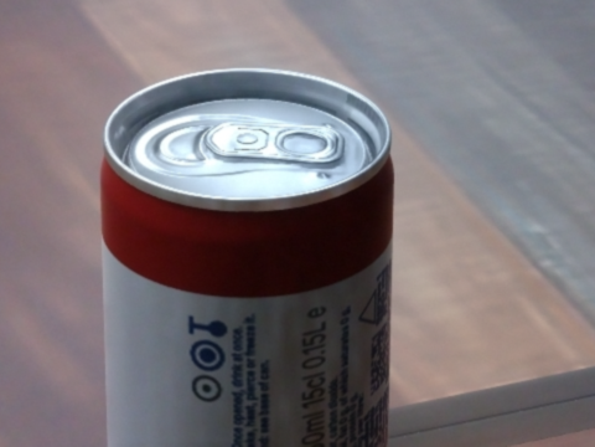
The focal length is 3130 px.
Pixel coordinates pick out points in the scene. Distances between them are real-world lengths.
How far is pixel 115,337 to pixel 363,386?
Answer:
1.8 inches
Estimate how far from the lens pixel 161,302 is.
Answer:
21.6 inches
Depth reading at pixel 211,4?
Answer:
32.4 inches
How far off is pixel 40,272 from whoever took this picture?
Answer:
27.3 inches
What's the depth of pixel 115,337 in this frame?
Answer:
22.2 inches
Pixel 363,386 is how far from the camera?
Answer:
22.2 inches
